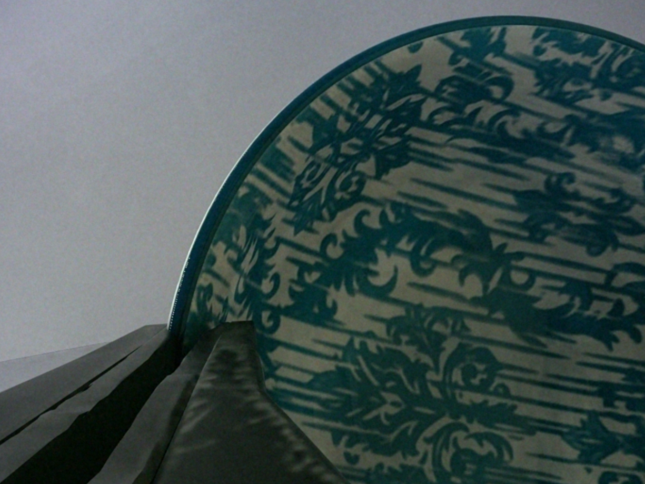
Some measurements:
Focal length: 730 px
In the real scene, pixel (x=466, y=450) and pixel (x=545, y=433) are separated by 2 cm, point to point.
From pixel (x=449, y=369) to pixel (x=634, y=165) it is 5 cm.
Between pixel (x=624, y=216) and pixel (x=282, y=137), the more distant from the lens is pixel (x=624, y=216).
Straight-line distance, pixel (x=282, y=179) to pixel (x=282, y=137): 1 cm.
Looking through the camera, pixel (x=449, y=369) is about 15 cm away.
From where the picture was taken, pixel (x=282, y=179) is about 11 cm away.
Pixel (x=634, y=165) sits 14 cm from the camera.
By my estimate, pixel (x=545, y=433) is 15 cm from the camera.
